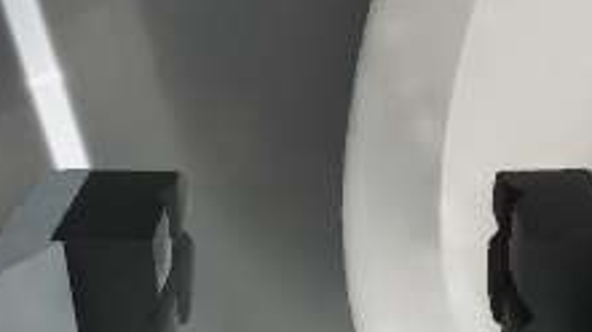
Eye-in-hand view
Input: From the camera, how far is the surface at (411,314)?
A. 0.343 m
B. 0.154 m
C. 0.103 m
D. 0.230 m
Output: C
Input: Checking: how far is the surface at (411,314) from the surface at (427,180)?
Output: 0.018 m
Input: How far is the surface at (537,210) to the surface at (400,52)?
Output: 0.022 m
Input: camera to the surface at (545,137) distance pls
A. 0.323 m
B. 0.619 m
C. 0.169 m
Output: C
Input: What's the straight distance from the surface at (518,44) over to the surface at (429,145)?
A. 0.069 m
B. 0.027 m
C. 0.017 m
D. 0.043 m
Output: A
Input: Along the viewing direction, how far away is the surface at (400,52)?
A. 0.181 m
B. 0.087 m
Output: B
